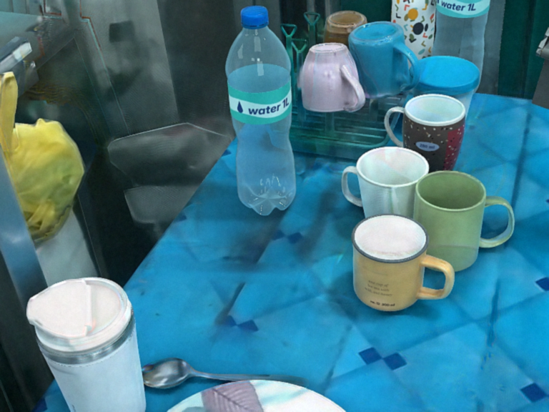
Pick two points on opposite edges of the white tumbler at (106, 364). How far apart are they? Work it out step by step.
Real span ~ 7.7 cm
Endpoints: (56, 380), (139, 355)
Apparent span = sqrt((139 - 56)**2 + (380 - 355)**2) = 87 px
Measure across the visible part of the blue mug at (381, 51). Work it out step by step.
Real span ~ 11.3 cm
Endpoints: (372, 22), (396, 94)
Apparent span = sqrt((396 - 372)**2 + (94 - 22)**2) = 76 px
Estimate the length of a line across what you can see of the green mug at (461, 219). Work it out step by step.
Real span ~ 10.6 cm
Endpoints: (428, 173), (480, 246)
Apparent span = sqrt((480 - 428)**2 + (246 - 173)**2) = 90 px
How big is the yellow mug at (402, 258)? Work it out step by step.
Real span ~ 10.6 cm
Endpoints: (400, 214), (405, 308)
Apparent span = sqrt((405 - 400)**2 + (308 - 214)**2) = 94 px
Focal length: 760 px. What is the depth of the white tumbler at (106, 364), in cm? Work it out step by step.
Distance = focal length * real span / apparent span = 760 * 7.7 / 87 = 67.3 cm
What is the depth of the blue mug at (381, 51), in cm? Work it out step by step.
Distance = focal length * real span / apparent span = 760 * 11.3 / 76 = 113.0 cm
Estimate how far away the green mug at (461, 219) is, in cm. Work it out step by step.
Distance = focal length * real span / apparent span = 760 * 10.6 / 90 = 89.5 cm
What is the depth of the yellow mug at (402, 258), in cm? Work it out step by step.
Distance = focal length * real span / apparent span = 760 * 10.6 / 94 = 85.7 cm
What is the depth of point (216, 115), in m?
1.676
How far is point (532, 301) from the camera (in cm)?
86.1
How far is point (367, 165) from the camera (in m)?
0.968
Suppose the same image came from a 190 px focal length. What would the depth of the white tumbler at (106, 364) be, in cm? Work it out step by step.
Distance = focal length * real span / apparent span = 190 * 7.7 / 87 = 16.8 cm
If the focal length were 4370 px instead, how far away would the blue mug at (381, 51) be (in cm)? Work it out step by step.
Distance = focal length * real span / apparent span = 4370 * 11.3 / 76 = 649.8 cm
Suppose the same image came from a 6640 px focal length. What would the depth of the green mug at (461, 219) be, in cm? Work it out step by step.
Distance = focal length * real span / apparent span = 6640 * 10.6 / 90 = 782.0 cm
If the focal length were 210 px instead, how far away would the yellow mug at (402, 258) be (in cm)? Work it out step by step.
Distance = focal length * real span / apparent span = 210 * 10.6 / 94 = 23.7 cm
